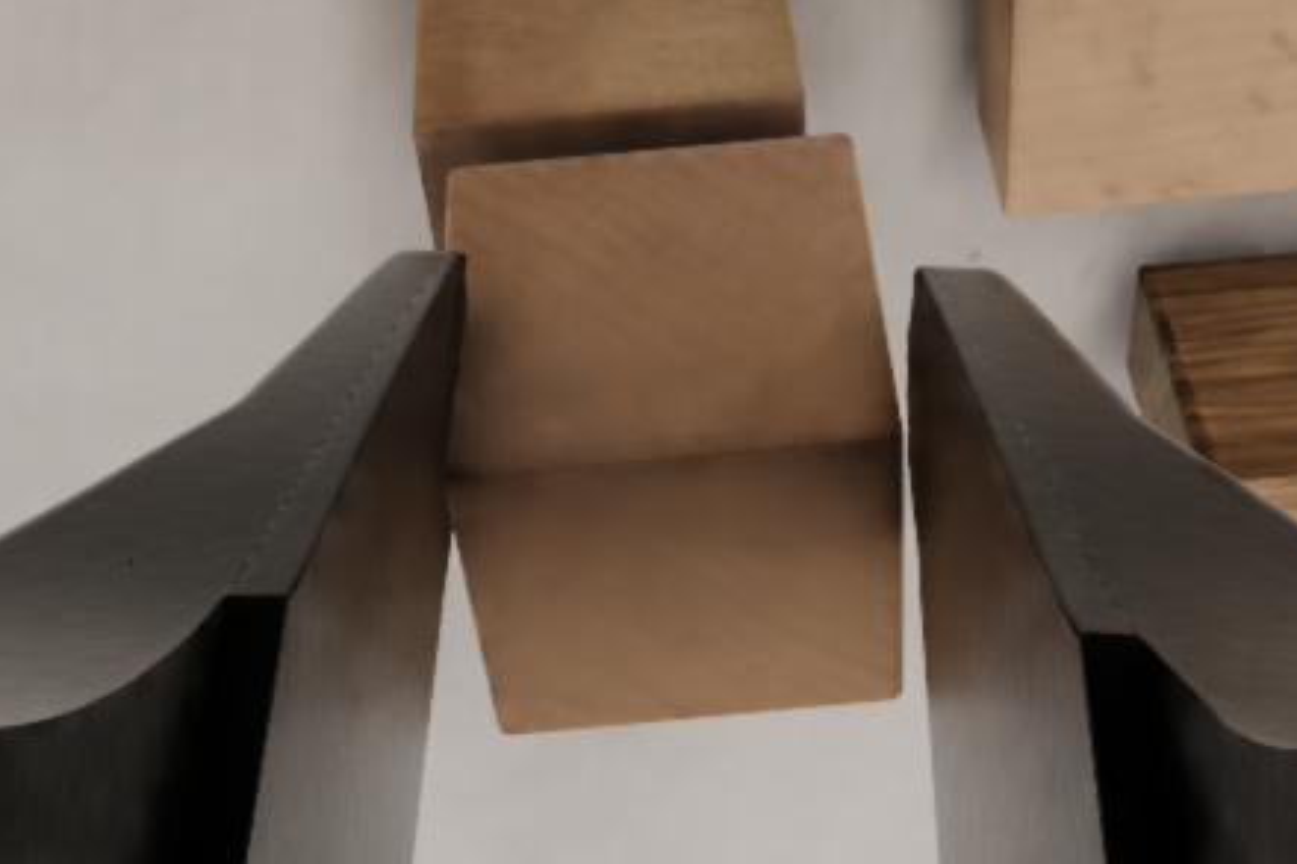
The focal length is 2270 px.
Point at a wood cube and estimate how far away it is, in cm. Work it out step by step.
Location: (626, 576)
Opposite edges: (646, 150), (698, 718)
Size in the image = √((698 - 646)² + (718 - 150)²) = 570 px
Actual size ≈ 4.1 cm
Distance from the camera = focal length · actual size / size in the image = 2270 · 4.1 / 570 = 16.3 cm
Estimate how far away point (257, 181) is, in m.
0.213
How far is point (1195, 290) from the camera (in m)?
0.226
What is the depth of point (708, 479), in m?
0.146
